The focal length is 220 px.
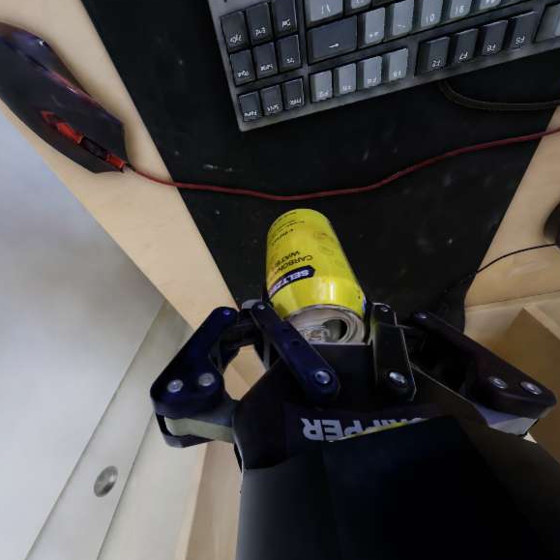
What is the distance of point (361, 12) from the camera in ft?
0.598

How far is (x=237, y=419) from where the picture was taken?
0.063 metres

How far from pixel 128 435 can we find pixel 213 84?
870mm

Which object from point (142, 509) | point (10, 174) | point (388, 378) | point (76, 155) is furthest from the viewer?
point (142, 509)

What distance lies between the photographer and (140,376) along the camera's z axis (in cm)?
70.4

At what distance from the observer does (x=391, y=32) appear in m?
0.176

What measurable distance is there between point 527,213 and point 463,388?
35.8 centimetres

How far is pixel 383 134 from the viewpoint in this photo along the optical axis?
0.800ft

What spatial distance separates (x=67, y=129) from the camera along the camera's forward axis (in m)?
0.203

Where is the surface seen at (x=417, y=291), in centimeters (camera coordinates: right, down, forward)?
(23.6, 2.7, 38.3)

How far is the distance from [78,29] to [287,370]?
318 mm

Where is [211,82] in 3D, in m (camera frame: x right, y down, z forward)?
(-0.065, -0.178, 0.214)

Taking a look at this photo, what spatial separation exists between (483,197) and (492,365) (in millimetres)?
294

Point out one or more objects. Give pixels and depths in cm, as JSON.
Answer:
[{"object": "dark cable", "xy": [533, 106], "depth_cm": 22.9}]

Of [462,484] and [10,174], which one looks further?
[10,174]

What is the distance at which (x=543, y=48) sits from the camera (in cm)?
19.1

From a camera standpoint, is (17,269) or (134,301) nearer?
(17,269)

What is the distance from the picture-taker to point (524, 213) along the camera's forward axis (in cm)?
30.6
